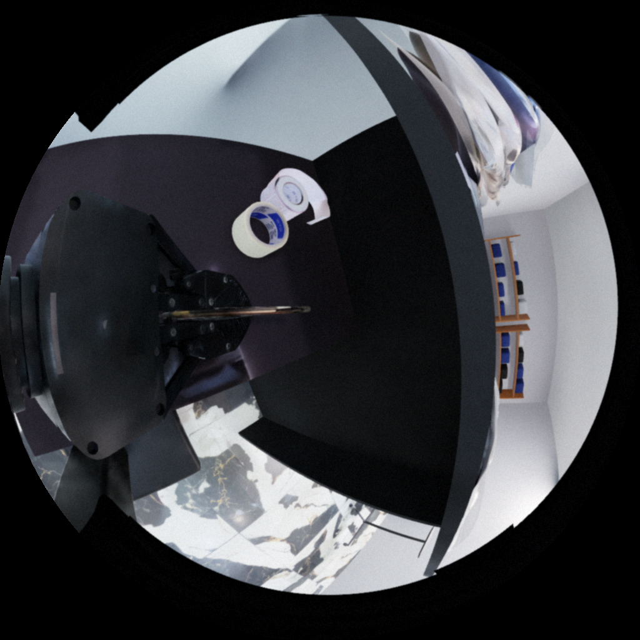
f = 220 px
Q1. How far are the translucent bag near 523,177 and the spot at pixel 353,480 from each other? A rough figure will do.
A1. 0.87 m.

Q2. Find the depth of the translucent bag near 523,177. A rough figure will do.
A2. 0.11 m.

Q3. The packing tape roll near 245,232 — depth? A rough figure will do.
A3. 0.32 m.

